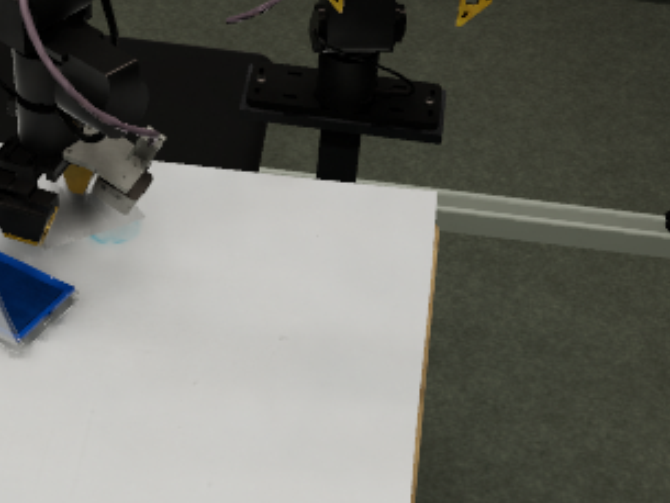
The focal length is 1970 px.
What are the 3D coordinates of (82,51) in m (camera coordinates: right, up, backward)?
(-0.215, 0.170, -1.689)

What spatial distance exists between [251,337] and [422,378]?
0.159 meters

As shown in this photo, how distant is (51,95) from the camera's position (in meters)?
1.736

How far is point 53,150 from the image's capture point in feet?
5.828

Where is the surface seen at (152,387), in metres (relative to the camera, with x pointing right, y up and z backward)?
(-0.159, -0.119, -1.722)

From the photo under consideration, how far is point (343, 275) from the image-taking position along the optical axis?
1.849 m

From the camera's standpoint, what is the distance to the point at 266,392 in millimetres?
1728

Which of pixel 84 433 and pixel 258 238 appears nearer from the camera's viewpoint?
pixel 84 433

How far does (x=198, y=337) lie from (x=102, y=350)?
87 millimetres

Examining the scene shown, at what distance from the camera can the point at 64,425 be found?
66.13 inches

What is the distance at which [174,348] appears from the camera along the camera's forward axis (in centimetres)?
176.1

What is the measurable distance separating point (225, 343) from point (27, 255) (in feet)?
0.700

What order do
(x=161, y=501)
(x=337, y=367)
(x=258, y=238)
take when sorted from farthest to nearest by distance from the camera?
1. (x=258, y=238)
2. (x=337, y=367)
3. (x=161, y=501)

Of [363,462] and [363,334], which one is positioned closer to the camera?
[363,462]

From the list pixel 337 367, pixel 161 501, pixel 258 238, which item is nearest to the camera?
pixel 161 501

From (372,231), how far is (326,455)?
29.9 cm

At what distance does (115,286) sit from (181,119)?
0.515 metres

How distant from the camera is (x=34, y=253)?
184.0cm

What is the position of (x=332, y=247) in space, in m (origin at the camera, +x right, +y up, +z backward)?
(-0.002, 0.004, -1.878)

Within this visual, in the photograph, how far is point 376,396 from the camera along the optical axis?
5.683 feet

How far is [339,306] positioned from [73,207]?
0.919ft

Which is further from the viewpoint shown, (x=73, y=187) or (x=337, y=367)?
(x=73, y=187)

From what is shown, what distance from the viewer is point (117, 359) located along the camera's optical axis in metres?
1.745
